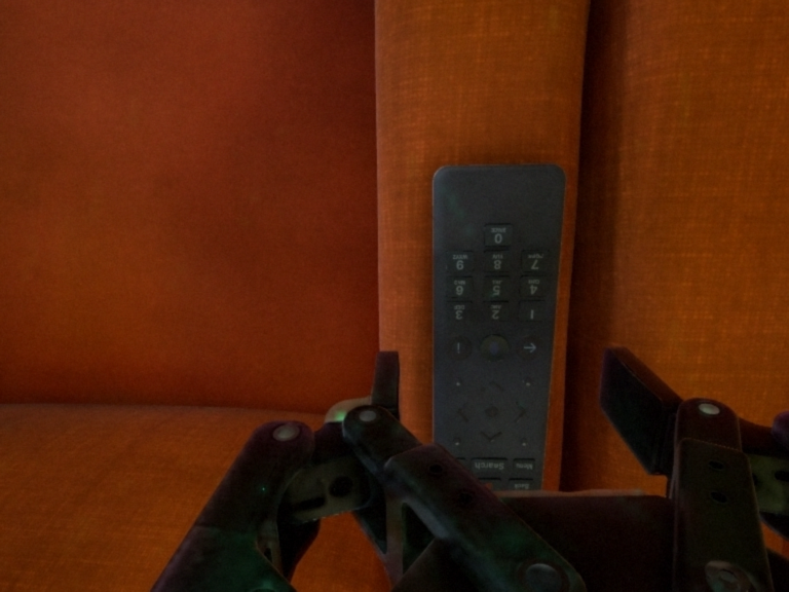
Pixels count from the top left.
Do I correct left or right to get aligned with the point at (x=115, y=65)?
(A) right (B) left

B

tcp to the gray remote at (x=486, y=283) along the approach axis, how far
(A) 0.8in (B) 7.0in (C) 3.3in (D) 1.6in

A

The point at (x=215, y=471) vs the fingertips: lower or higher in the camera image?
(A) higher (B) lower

B

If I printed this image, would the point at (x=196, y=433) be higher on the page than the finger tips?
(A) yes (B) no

B

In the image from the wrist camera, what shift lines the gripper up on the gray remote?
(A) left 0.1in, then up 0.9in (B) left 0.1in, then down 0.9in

A

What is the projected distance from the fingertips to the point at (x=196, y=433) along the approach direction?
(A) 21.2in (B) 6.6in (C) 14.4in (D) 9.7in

B

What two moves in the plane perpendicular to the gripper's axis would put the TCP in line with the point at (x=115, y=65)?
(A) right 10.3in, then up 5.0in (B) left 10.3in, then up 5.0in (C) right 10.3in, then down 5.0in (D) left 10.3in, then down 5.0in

B

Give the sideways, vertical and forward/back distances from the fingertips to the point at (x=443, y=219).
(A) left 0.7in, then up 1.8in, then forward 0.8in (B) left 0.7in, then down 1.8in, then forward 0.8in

A

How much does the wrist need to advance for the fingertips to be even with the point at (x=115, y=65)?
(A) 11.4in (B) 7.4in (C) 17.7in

A

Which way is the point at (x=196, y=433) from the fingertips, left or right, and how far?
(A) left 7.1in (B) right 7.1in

A

